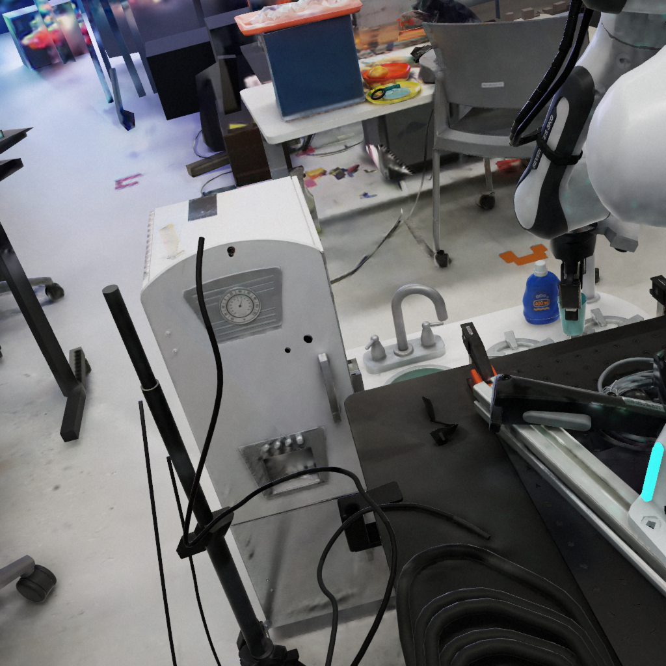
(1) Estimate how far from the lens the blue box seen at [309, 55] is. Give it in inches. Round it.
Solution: About 87in.
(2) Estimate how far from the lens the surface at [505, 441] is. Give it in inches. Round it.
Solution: About 31in.
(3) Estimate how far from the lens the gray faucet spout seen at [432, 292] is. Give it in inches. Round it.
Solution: About 50in.
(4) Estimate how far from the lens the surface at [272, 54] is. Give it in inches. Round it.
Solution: About 86in.
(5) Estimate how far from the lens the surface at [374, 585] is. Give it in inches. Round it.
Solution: About 55in.
